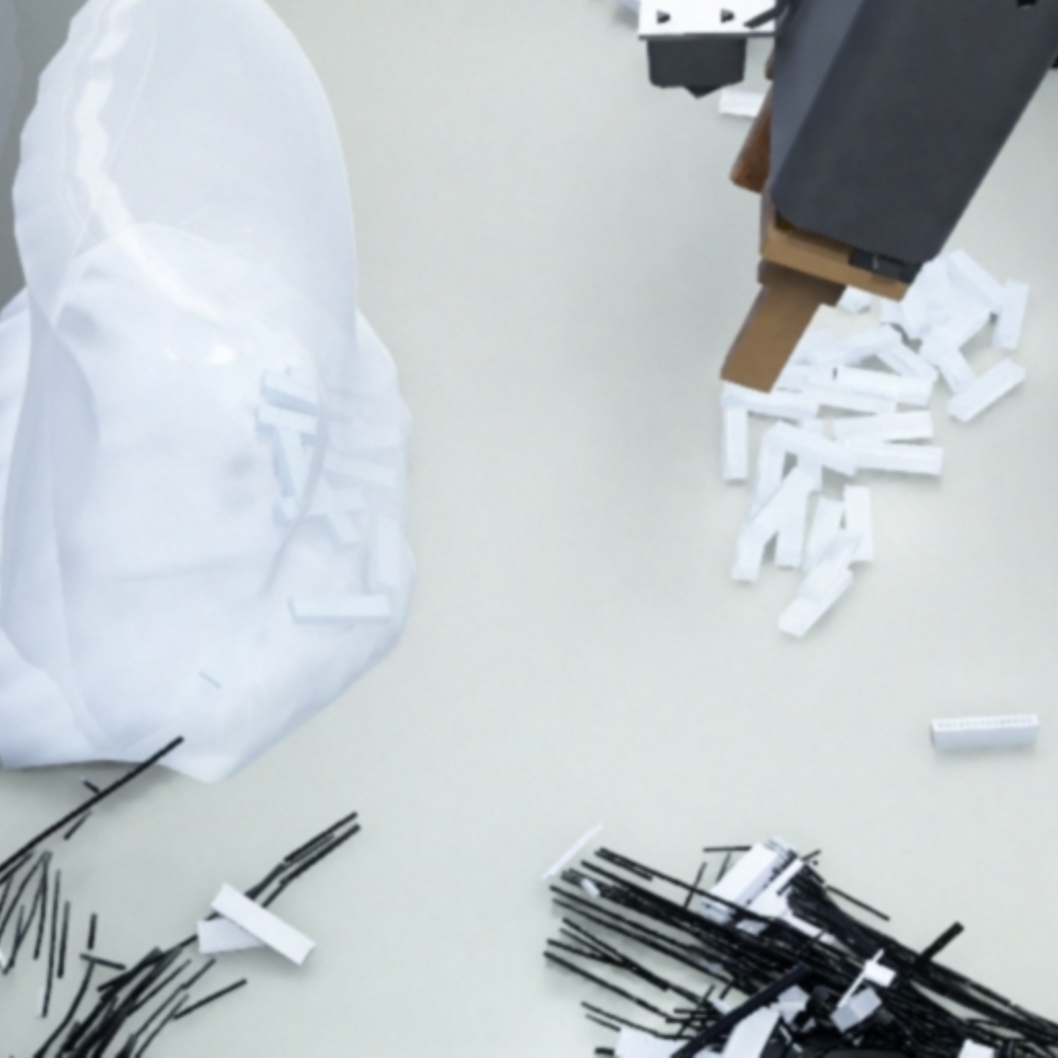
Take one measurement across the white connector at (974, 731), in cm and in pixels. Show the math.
True size ≈ 3.1 cm
Endpoints: (932, 734), (1039, 728)
Size in pixels = √((1039 - 932)² + (734 - 728)²) = 107 px
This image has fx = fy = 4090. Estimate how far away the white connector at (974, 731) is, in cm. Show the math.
Distance = focal length · true size / size in pixels = 4090 · 3.1 / 107 = 118.5 cm
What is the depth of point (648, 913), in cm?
113.6
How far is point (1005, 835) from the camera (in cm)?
116.9
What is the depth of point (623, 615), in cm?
124.1
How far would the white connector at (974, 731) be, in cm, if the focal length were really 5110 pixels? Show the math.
Distance = focal length · true size / size in pixels = 5110 · 3.1 / 107 = 148.0 cm
